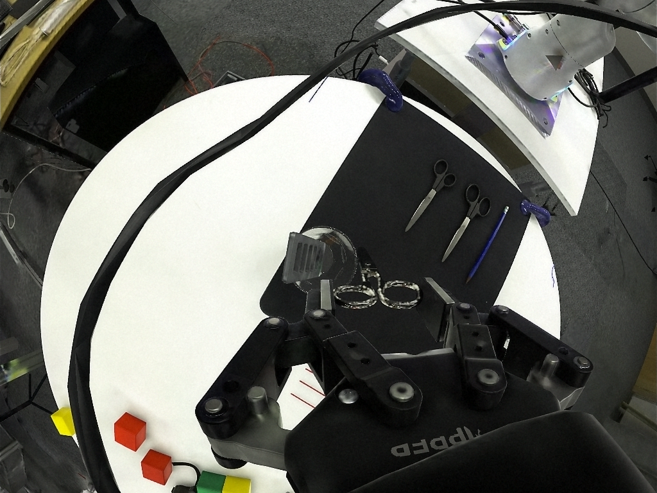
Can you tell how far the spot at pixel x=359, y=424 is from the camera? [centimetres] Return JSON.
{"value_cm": 6.2}
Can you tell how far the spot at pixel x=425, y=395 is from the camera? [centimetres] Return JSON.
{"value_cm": 7.0}
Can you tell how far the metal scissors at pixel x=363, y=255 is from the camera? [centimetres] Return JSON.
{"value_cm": 24.3}
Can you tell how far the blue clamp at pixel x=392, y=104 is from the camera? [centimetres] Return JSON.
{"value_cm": 43.4}
